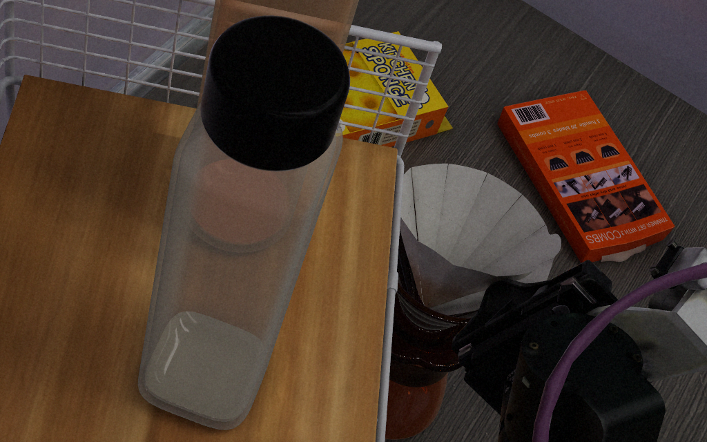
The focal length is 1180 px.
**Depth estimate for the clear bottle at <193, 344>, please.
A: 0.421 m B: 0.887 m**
A

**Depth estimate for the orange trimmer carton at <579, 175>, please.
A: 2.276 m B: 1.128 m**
B

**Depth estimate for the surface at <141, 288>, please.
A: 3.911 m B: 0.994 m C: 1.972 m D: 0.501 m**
D

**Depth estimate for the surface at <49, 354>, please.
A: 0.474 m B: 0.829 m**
A

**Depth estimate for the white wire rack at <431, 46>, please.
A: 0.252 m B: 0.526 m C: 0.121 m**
B

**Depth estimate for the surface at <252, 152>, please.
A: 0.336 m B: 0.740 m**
A

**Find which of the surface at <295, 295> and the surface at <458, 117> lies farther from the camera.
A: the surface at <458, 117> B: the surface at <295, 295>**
A

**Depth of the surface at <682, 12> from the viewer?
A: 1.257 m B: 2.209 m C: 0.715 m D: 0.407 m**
A

